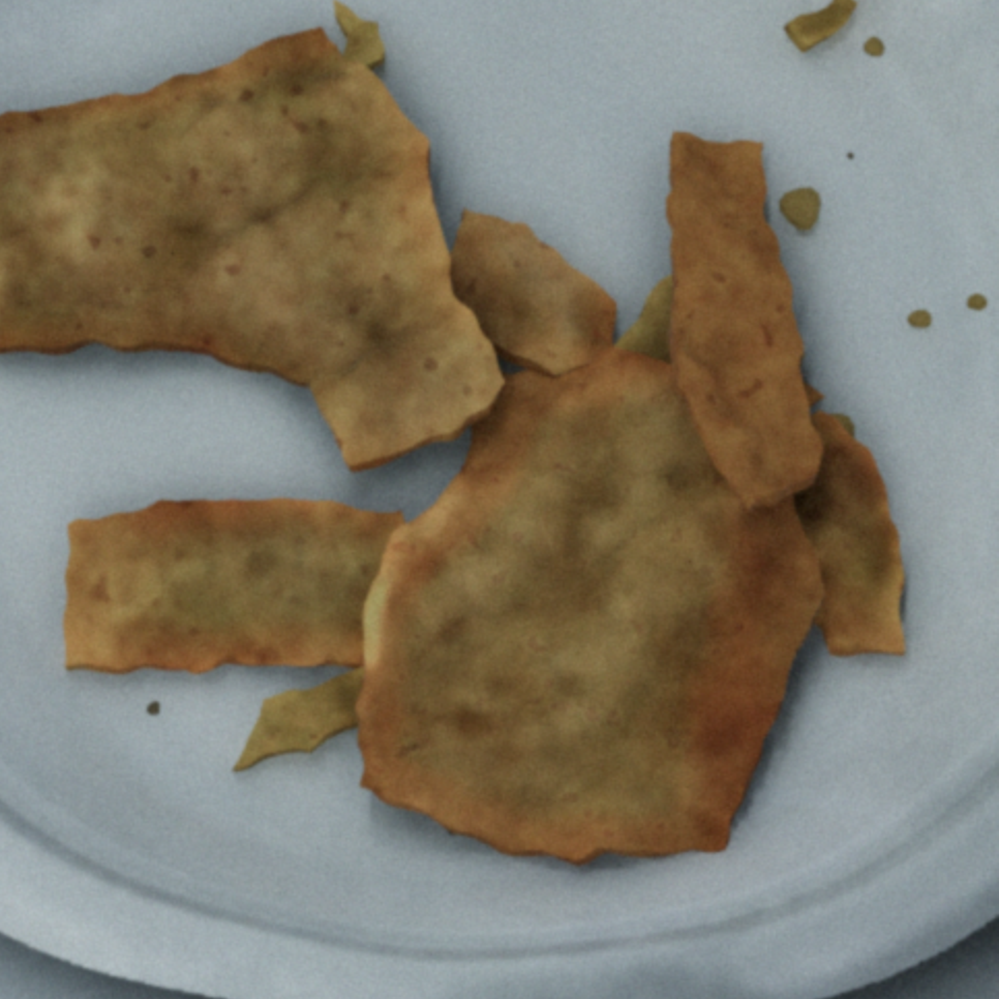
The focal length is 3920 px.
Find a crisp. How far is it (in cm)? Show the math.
Pixel: (747, 381)
Endpoints: (670, 330), (791, 307)
Size in the image = sqrt((791 - 670)^2 + (330 - 307)^2) = 123 px
Physical size: about 1.2 cm
Distance from the camera = focal length * physical size / size in the image = 3920 * 1.2 / 123 = 38.2 cm
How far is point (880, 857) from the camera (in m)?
0.344
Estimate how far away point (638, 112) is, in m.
0.380
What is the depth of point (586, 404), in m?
0.364
